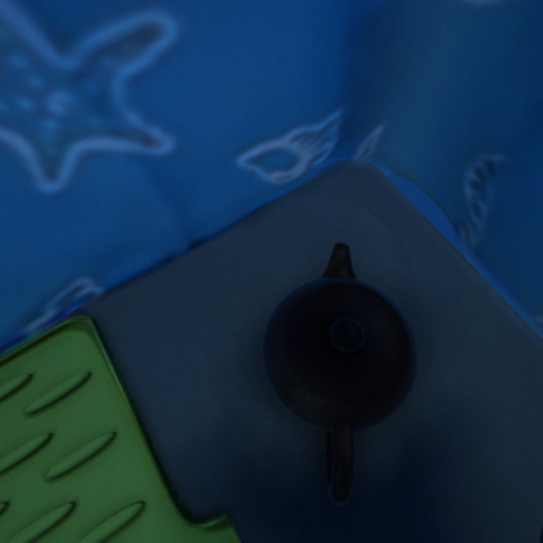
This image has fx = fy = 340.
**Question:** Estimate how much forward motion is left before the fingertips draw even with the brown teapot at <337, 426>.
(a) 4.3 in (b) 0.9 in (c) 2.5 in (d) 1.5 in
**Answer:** c

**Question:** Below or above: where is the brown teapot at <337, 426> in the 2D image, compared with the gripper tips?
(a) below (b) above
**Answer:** b

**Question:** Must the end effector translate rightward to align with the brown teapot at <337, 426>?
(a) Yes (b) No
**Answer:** a

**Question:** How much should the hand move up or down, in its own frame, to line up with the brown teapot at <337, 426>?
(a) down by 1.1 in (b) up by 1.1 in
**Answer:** a

